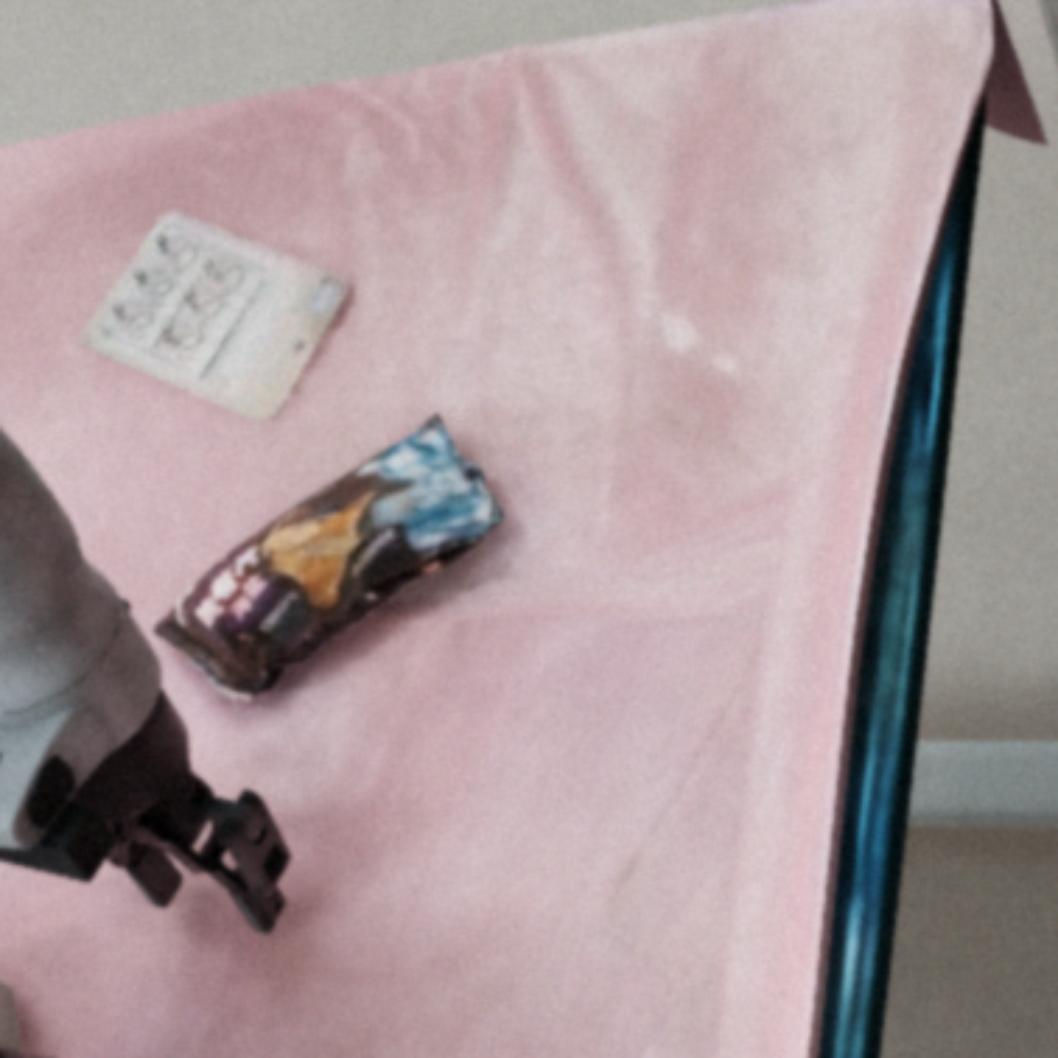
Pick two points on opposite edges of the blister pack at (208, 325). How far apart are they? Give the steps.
Actual size ≈ 10.5 cm
Opposite edges: (182, 388), (246, 238)
Apparent size = √((246 − 182)² + (388 − 238)²) = 163 px
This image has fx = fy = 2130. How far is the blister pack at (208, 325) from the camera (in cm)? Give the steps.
Distance from the camera = focal length × actual size ÷ apparent size = 2130 × 10.5 ÷ 163 = 137.2 cm
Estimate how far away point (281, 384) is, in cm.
126.2
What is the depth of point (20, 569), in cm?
90.1
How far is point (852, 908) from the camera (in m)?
1.001
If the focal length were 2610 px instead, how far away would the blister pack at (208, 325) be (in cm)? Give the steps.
Distance from the camera = focal length × actual size ÷ apparent size = 2610 × 10.5 ÷ 163 = 168.1 cm
